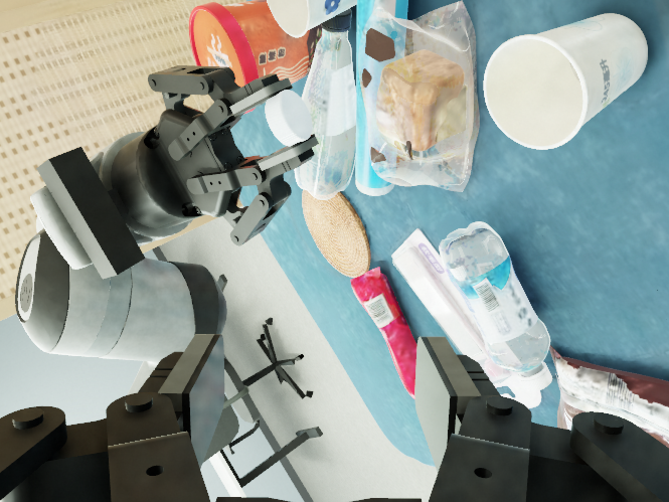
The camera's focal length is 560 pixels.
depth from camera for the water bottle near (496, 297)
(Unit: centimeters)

52.9 centimeters

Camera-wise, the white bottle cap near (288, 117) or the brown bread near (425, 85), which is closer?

The white bottle cap

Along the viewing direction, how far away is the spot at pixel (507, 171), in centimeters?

50.6 centimeters

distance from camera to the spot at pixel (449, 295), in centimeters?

66.7 centimeters

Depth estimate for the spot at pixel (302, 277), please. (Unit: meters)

1.022 meters

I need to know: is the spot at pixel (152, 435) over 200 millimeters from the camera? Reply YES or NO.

NO

